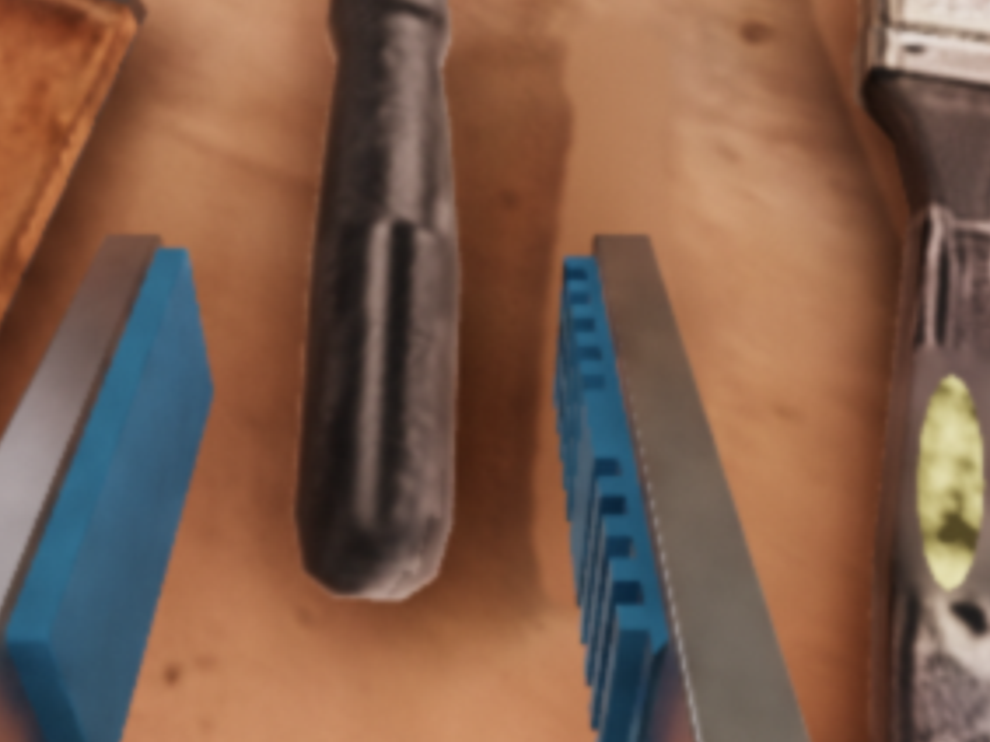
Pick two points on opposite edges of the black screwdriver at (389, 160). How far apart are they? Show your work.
Actual size ≈ 1.7 cm
Opposite edges: (322, 156), (450, 164)
Size in the image = √((450 − 322)² + (164 − 156)²) = 128 px
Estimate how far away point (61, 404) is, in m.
0.088
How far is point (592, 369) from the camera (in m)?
0.094
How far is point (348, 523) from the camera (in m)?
0.114
